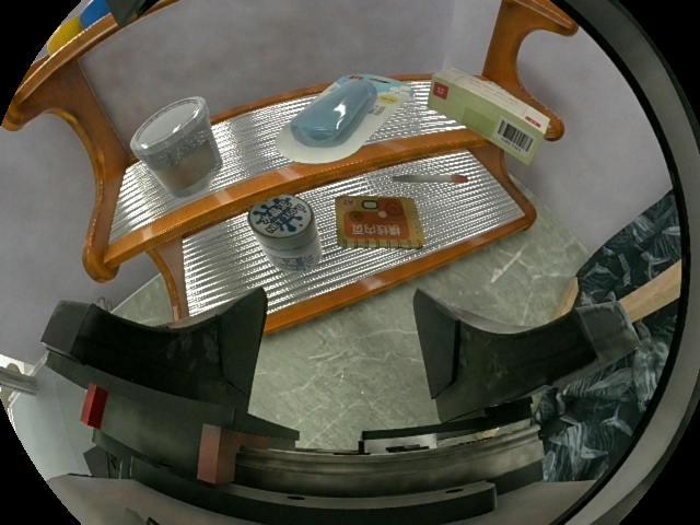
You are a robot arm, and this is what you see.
What's the range from the camera to the round container at (194, 175), in inches? 5.5 in
How far does the camera sit from the light green carton at (486, 102), in inches? 6.4 in
What's the z-distance of pixel (544, 315) from the camera, in inches? 10.7 in
How do pixel (184, 186) and pixel (543, 224) compare, which is closer to the camera? pixel (184, 186)
Is pixel (432, 435) in excess of 6.2 in from the lens? (Y/N) N
Out of pixel (313, 351) and pixel (422, 294), which one is the farther away? pixel (313, 351)
How far into the scene is pixel (583, 284), counting from the camera, in inches? 9.8 in
How distant is the round container at (194, 175) from the light green carton at (486, 102), in inches? 8.9 in
